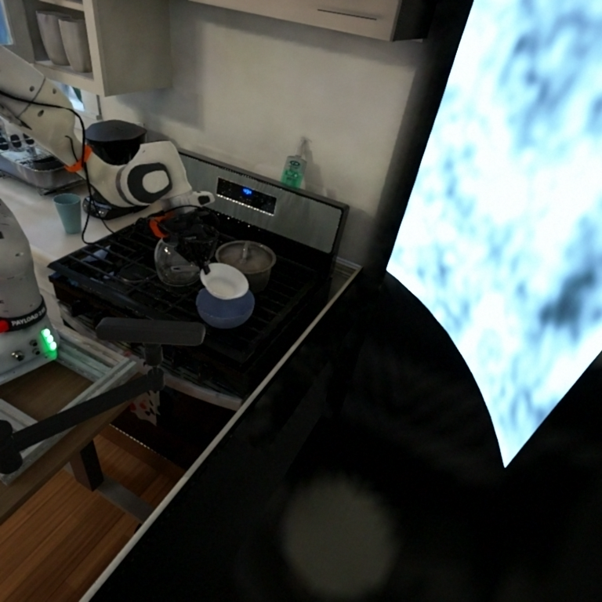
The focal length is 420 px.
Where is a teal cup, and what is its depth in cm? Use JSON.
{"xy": [73, 212], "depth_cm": 149.3}
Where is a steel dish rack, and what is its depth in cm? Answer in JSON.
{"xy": [22, 174], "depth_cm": 170.3}
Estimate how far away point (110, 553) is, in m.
1.55
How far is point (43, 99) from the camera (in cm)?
75.4
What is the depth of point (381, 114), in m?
1.31
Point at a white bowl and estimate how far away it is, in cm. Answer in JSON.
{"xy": [230, 284], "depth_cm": 120.1}
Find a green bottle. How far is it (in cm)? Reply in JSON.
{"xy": [296, 170], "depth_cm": 145.4}
